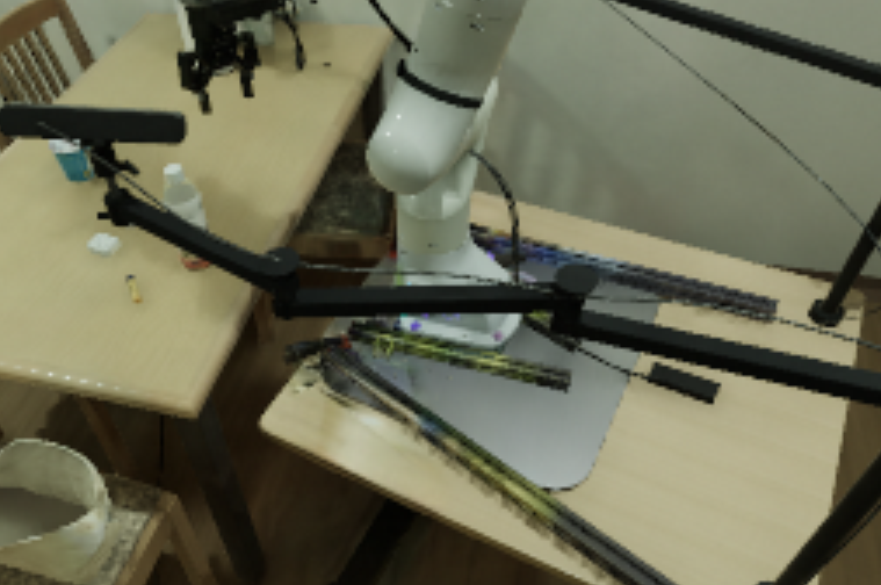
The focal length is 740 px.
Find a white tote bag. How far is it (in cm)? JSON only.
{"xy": [29, 503], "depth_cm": 142.7}
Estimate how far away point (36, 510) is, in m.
1.416
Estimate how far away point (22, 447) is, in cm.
126.7
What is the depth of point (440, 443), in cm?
107.4
